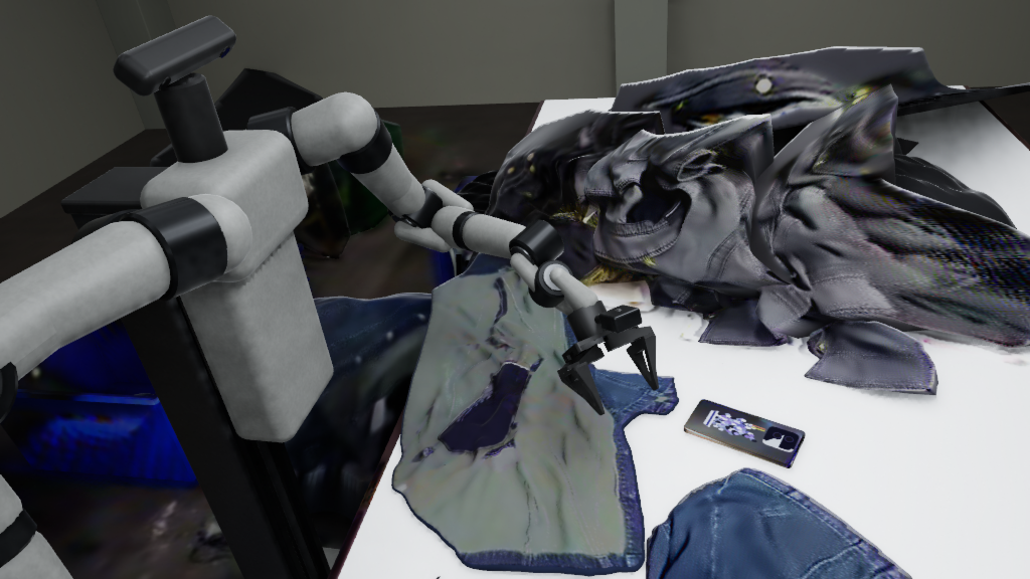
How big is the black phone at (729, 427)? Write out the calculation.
True size ~ 16.1 cm
Endpoints: (691, 415), (798, 450)
Size in the image = sqrt((798 - 691)**2 + (450 - 415)**2) = 113 px
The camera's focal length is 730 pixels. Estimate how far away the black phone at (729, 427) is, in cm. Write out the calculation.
Depth = focal length * true size / size in the image = 730 * 16.1 / 113 = 104.0 cm
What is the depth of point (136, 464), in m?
2.172
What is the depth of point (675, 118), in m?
1.624
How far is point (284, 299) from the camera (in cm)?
99.5
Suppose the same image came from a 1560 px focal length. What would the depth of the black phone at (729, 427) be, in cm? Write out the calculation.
Depth = focal length * true size / size in the image = 1560 * 16.1 / 113 = 222.3 cm
